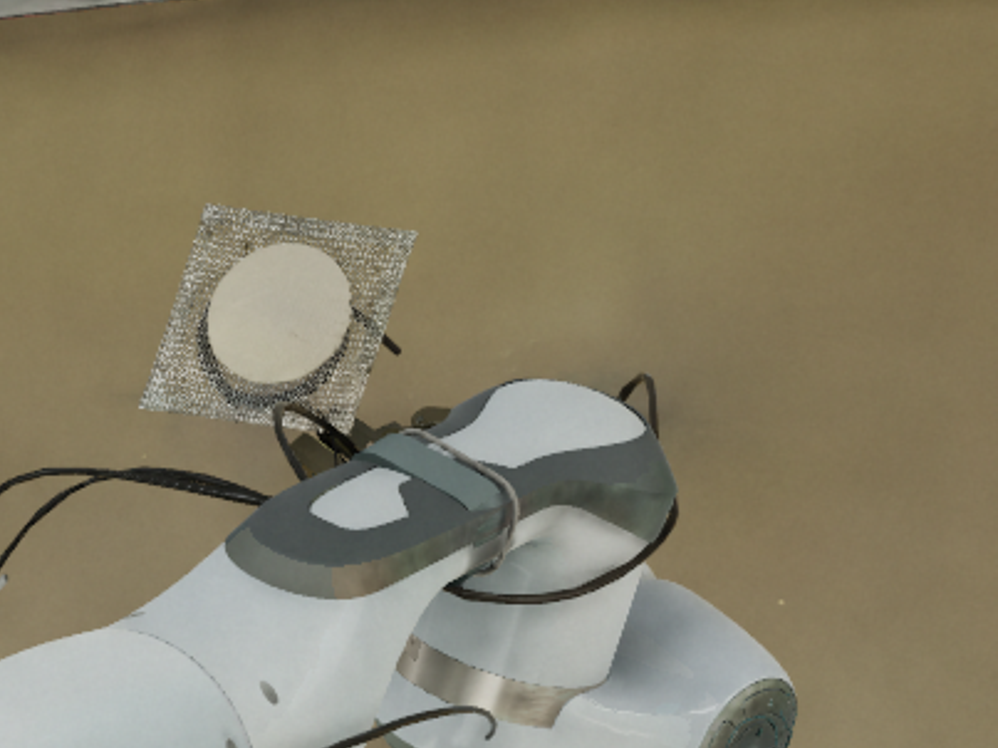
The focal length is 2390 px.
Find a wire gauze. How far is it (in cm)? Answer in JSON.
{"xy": [300, 315], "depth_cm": 128.3}
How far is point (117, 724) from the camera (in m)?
0.754
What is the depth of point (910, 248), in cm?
142.8
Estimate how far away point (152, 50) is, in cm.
163.5
